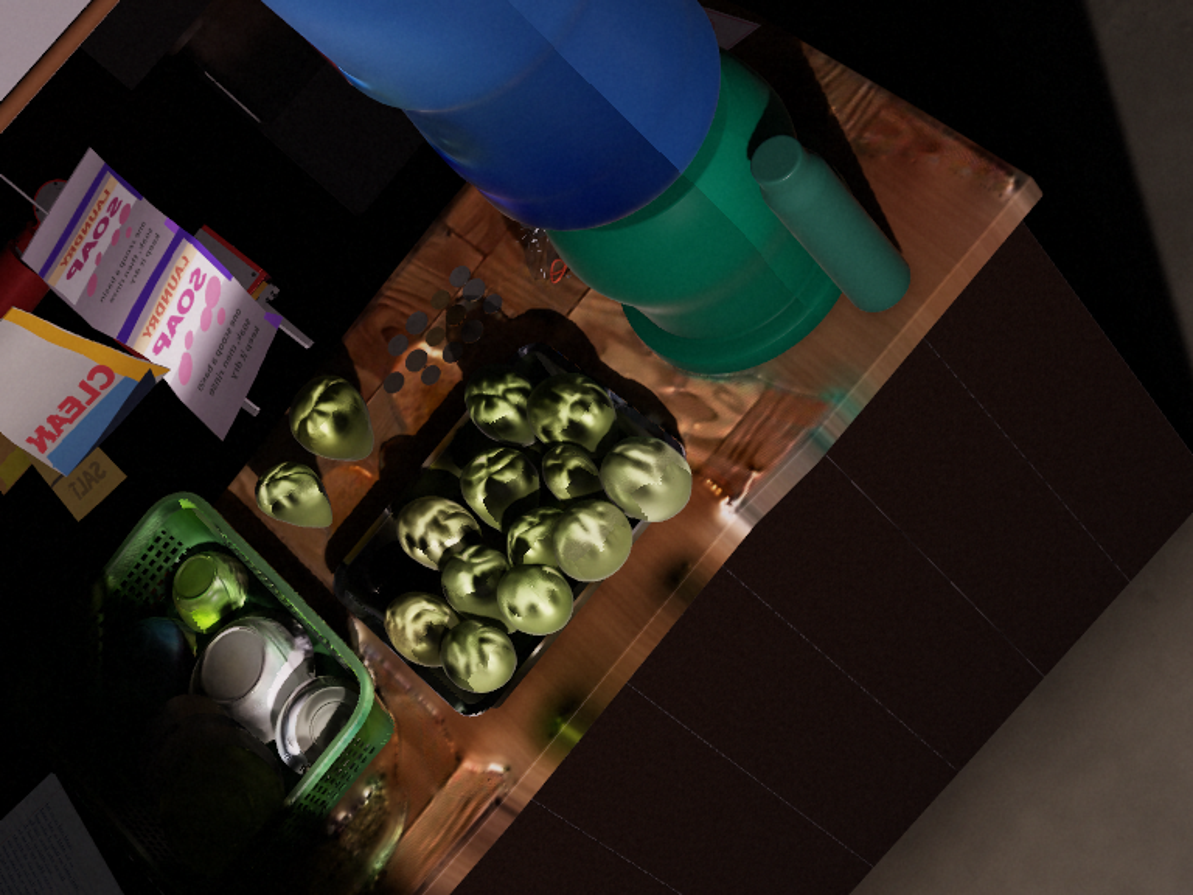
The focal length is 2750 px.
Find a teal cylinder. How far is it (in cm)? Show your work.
Location: (830, 226)
Endpoints: (803, 245), (855, 200)
Apparent size = sqrt((855 - 803)**2 + (245 - 200)**2) = 69 px
True size ~ 6.4 cm
Distance from the camera = focal length * true size / apparent size = 2750 * 6.4 / 69 = 255.1 cm
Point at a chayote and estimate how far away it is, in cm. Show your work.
Location: (500, 487)
Endpoints: (473, 510), (529, 460)
Apparent size = sqrt((529 - 473)**2 + (510 - 460)**2) = 75 px
True size ~ 7.3 cm
Distance from the camera = focal length * true size / apparent size = 2750 * 7.3 / 75 = 267.7 cm
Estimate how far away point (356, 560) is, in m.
2.76
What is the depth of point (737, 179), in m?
2.51
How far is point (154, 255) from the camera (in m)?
2.29
